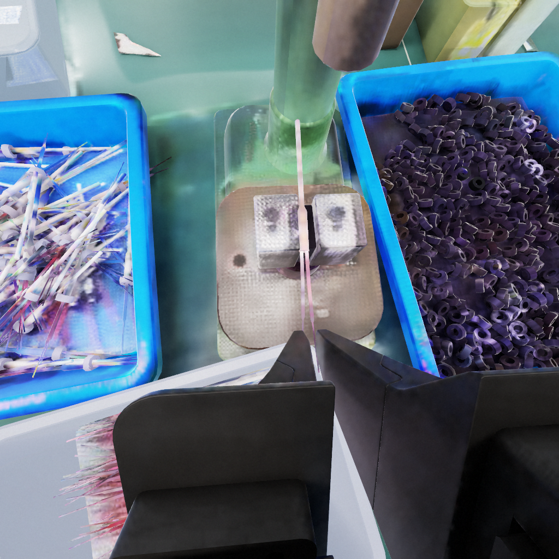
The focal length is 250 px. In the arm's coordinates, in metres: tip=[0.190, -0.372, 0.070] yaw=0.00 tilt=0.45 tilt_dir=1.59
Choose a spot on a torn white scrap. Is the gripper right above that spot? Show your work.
Torn white scrap: at (128, 45)
Going straight down, the gripper lands at: (294, 339)
Gap right in the picture ≈ -0.143 m
Gap up in the picture ≈ 0.283 m
Picture right, in the arm's axes = (cos(yaw), sin(yaw)) = (cos(0.00), sin(0.00)) = (1.000, 0.000)
Picture up, in the arm's axes = (-sin(yaw), cos(yaw)) = (0.000, 1.000)
Move = gap right × picture right + gap up × picture up = -0.143 × (1.000, 0.000) + 0.283 × (0.000, 1.000) = (-0.143, 0.283) m
New position = tip + move = (0.190, -0.372) + (-0.143, 0.283) = (0.047, -0.089) m
Length of the move = √((-0.143)² + 0.283²) = 0.317 m
Lined up (within 0.02 m)? 0.317 ≥ 0.02, so no
